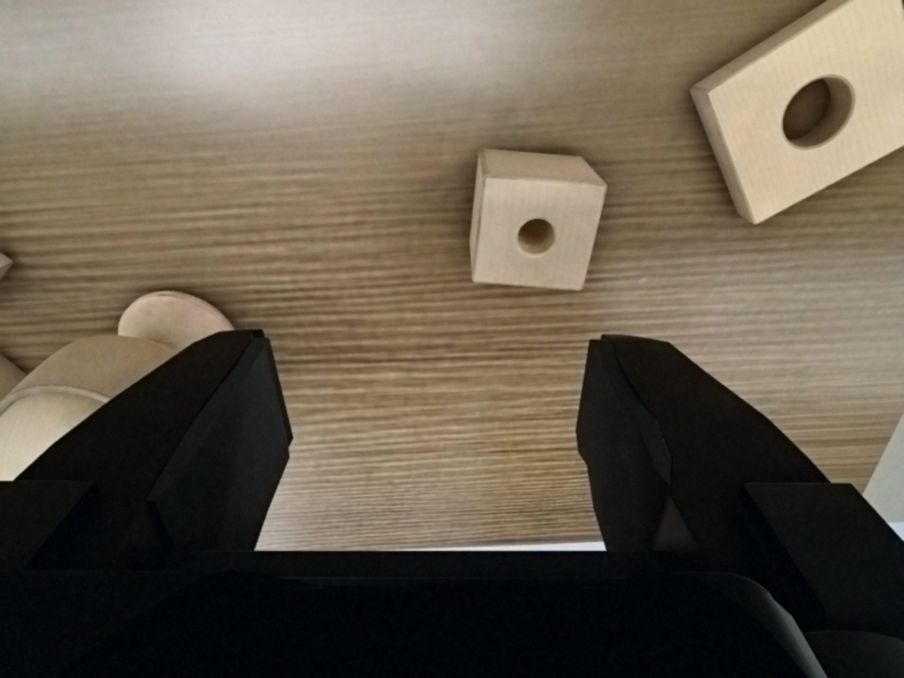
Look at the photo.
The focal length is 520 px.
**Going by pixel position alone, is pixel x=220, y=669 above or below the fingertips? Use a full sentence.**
Pixel x=220, y=669 appears below the fingertips in the picture.

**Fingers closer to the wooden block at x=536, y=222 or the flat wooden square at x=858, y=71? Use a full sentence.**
Out of the flat wooden square at x=858, y=71 and the wooden block at x=536, y=222, the TCP is closer to the wooden block.

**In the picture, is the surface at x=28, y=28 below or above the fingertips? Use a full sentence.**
The surface at x=28, y=28 appears above the fingertips in the picture.

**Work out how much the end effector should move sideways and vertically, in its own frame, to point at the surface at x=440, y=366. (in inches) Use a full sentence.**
To line the gripper up with the surface at x=440, y=366 in its own frame, it should move 0.1 inches to the left and 2.2 inches down.

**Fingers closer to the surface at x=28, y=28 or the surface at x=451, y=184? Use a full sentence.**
Out of the surface at x=451, y=184 and the surface at x=28, y=28, the TCP is closer to the surface at x=451, y=184.

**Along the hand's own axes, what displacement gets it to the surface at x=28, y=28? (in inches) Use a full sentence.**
Measured from the fingertips in gripper coordinates, the surface at x=28, y=28 lies 4.2 inches to the left, 2.0 inches up and 3.4 inches forward.

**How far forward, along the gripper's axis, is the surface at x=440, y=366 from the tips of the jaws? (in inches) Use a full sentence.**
The forward offset of the surface at x=440, y=366 from the gripper's fingertips along the gripper's axis is 3.4 inches.

